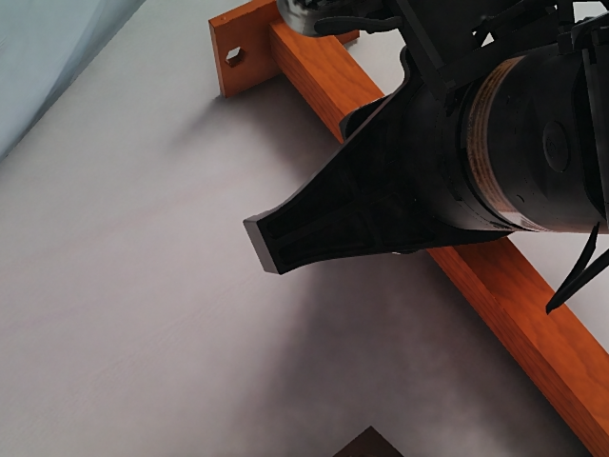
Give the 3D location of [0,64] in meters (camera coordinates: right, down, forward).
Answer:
(-0.121, -0.065, 0.543)

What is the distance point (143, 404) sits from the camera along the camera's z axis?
51.7cm

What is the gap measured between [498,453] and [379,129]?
0.124 meters

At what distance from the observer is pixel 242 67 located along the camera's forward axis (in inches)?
23.77

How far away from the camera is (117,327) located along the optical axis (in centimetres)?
54.0

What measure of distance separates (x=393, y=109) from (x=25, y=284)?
0.592 feet

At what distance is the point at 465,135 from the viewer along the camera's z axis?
1.365 ft

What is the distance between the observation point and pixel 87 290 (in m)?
0.553

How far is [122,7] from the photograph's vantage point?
2.165 feet

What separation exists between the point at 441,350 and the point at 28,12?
0.208m

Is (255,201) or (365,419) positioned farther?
(255,201)

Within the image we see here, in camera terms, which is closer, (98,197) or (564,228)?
(564,228)

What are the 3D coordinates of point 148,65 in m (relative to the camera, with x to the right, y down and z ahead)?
(-0.072, -0.075, 0.631)

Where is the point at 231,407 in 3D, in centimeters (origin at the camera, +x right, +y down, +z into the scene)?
(-2.7, 6.7, 51.3)

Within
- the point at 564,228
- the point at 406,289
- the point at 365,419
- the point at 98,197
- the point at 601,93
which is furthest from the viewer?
the point at 98,197

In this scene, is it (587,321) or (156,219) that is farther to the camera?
(156,219)

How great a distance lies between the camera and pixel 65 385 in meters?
0.525

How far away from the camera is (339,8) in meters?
0.427

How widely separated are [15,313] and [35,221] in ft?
0.156

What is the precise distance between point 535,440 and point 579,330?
43mm

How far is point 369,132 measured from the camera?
0.471 metres

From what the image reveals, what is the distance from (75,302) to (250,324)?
2.85 inches

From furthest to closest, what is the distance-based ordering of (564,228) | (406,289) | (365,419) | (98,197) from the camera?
1. (98,197)
2. (406,289)
3. (365,419)
4. (564,228)
